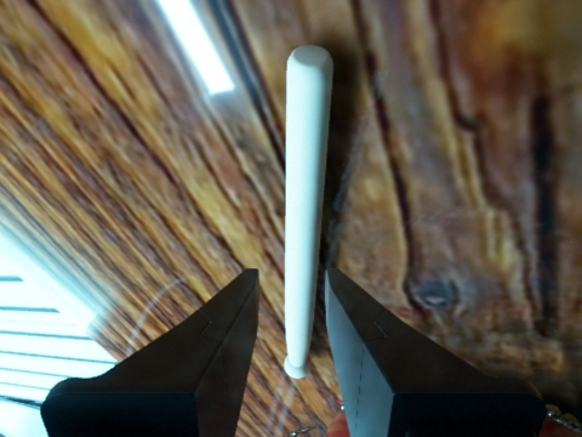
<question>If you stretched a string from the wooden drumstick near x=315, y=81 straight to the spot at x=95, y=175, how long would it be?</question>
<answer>Around 5.6 inches.</answer>
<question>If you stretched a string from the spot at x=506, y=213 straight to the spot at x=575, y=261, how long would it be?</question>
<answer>Around 1.5 inches.</answer>
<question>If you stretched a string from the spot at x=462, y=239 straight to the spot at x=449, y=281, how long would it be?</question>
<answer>Around 1.2 inches.</answer>
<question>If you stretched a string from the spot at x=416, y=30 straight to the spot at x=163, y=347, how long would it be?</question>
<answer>Around 4.5 inches.</answer>
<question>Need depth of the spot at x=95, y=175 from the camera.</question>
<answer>Its depth is about 10.4 inches.</answer>
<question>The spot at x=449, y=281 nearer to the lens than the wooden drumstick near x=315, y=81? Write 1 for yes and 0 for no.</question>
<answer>0</answer>
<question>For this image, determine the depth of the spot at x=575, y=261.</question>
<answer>The depth is 8.5 inches.</answer>
